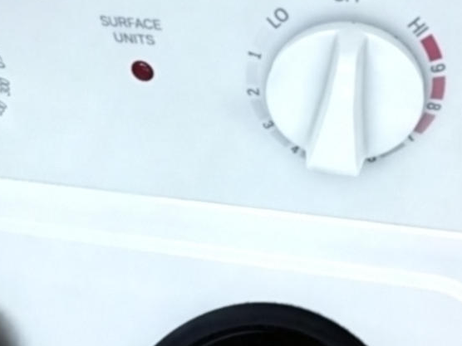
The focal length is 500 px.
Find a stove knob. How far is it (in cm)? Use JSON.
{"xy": [356, 80], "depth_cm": 14.0}
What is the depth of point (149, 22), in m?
0.162
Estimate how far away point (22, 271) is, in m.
0.346
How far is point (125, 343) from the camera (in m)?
0.319
